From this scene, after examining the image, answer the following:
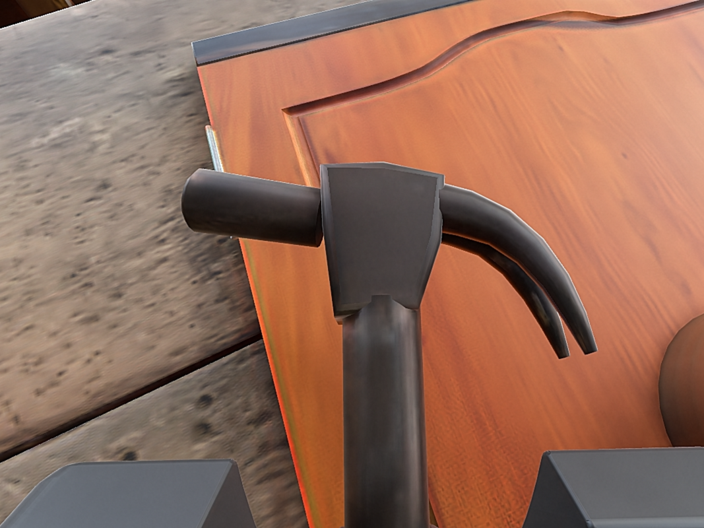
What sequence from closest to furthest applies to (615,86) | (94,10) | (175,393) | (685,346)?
1. (685,346)
2. (175,393)
3. (615,86)
4. (94,10)

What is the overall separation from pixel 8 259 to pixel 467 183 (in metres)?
0.270

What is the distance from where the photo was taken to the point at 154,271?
264mm

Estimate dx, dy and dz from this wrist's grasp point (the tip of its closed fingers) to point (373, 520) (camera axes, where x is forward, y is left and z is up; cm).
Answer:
(-2.0, 0.4, 1.7)

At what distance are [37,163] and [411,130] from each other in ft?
0.786

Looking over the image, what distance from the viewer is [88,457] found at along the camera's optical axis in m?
0.228

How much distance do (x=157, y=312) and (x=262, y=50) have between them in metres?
0.185

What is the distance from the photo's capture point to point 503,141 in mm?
269

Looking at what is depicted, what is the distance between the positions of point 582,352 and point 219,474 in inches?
8.40

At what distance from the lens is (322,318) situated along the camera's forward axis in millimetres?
230

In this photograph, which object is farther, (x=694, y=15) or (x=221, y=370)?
(x=694, y=15)

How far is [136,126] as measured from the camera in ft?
1.012

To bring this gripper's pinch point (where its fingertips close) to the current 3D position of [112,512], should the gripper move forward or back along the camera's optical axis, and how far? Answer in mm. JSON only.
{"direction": "back", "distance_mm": 99}

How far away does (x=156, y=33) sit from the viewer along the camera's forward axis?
1.132ft

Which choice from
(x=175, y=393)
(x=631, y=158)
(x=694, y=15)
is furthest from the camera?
(x=694, y=15)

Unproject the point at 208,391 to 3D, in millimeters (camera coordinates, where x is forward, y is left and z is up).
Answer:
(237, 74, -66)

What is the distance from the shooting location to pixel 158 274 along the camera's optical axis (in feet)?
0.865

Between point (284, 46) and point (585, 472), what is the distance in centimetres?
32.2

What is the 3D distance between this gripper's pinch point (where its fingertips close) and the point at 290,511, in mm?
87

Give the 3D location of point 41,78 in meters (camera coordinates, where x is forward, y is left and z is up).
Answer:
(0.331, 0.220, 0.132)

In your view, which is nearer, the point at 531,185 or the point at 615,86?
the point at 531,185

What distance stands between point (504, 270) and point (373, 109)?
0.164 metres

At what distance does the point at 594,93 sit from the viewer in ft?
0.919

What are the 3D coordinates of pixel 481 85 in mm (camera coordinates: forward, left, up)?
(287, -84, 115)

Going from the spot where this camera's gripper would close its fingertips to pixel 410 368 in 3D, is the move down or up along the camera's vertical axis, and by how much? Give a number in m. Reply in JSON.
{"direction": "up", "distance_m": 0.055}

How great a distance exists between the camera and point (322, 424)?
0.210m
